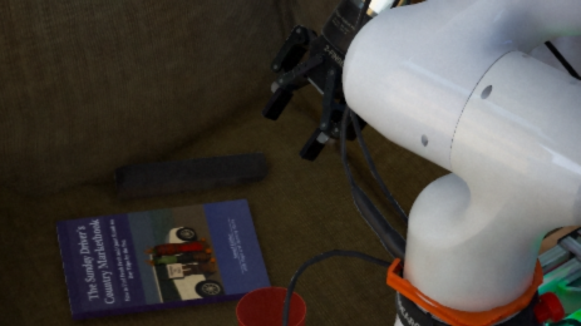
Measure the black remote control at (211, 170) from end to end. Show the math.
Physical span ~ 18.3 cm
Edge pixels: (115, 184), (265, 163)
Span in the image = sqrt((265 - 115)**2 + (184 - 163)**2) = 151 px
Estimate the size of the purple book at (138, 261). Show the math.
Physical span ~ 22.7 cm
Edge pixels: (64, 271), (259, 246)
Span in the image = sqrt((259 - 64)**2 + (271 - 246)**2) = 197 px
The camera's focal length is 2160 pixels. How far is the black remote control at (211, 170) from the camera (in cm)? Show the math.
Depth = focal length * physical span / span in the image = 2160 * 18.3 / 151 = 261.8 cm
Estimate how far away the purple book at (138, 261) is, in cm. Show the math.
Depth = focal length * physical span / span in the image = 2160 * 22.7 / 197 = 248.9 cm
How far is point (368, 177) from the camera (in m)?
2.614
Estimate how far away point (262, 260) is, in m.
2.480
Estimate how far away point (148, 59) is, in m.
2.528
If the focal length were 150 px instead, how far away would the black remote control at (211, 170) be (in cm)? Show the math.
Depth = focal length * physical span / span in the image = 150 * 18.3 / 151 = 18.2 cm
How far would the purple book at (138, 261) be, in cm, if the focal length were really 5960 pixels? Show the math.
Depth = focal length * physical span / span in the image = 5960 * 22.7 / 197 = 686.8 cm
